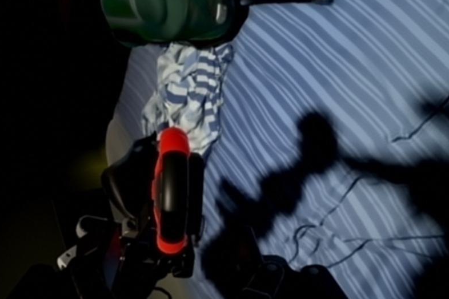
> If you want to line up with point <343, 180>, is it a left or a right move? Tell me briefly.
Hmm, right.
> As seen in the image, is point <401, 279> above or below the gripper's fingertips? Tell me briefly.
Point <401, 279> appears below the gripper's fingertips in the image.
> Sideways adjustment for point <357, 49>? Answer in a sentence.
That's 27.9 cm to the right.
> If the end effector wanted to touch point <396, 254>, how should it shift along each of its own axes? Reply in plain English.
Looks like 35.5 cm to the right, 16.6 cm down and 15.8 cm forward.
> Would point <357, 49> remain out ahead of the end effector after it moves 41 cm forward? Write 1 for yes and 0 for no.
0
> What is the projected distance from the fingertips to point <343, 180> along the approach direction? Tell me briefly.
Point <343, 180>: 26.2 cm.
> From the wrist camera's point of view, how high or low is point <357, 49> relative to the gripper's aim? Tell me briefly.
Estimate: 15.1 cm up.
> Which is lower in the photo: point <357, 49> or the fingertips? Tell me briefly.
The fingertips are lower in the photo.
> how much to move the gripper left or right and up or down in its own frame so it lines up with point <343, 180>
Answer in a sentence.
To center point <343, 180> on the tool axis, the gripper moves 27.5 cm to the right and 6.9 cm down.
